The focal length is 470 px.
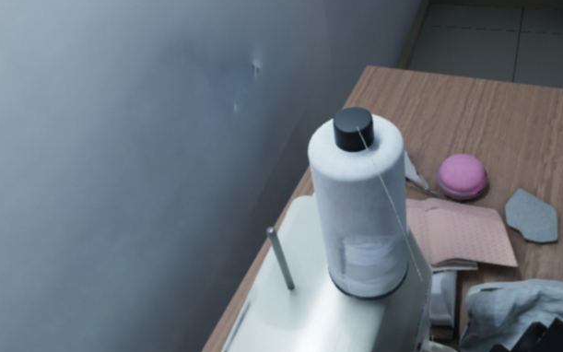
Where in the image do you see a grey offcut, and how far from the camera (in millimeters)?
(522, 207), 595 millimeters

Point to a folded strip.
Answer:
[463,266]

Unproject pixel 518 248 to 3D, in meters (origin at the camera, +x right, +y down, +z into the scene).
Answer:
(0.295, 0.090, 0.572)

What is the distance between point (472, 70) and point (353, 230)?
1.907 m

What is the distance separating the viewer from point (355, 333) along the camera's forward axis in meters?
0.272

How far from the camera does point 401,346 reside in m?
0.303

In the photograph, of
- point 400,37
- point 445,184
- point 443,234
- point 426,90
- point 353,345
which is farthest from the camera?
point 400,37

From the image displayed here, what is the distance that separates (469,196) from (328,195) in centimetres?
45.7

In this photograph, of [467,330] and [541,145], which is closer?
[467,330]

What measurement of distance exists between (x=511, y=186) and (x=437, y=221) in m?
0.141

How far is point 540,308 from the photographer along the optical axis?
0.496 metres

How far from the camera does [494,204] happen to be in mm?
620

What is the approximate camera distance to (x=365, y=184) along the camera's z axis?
0.685 feet

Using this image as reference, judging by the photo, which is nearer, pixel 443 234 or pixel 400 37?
pixel 443 234

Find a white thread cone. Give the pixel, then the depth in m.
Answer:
[357, 243], 0.241 m

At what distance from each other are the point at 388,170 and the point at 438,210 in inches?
16.25

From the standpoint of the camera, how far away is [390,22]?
5.520ft

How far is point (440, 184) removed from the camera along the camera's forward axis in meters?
0.634

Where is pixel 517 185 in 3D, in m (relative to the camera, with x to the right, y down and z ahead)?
(0.325, 0.013, 0.632)

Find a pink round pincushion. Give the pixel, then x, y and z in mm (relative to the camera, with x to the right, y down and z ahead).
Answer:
(465, 183), at (244, 10, 610)

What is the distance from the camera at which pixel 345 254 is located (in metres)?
0.253
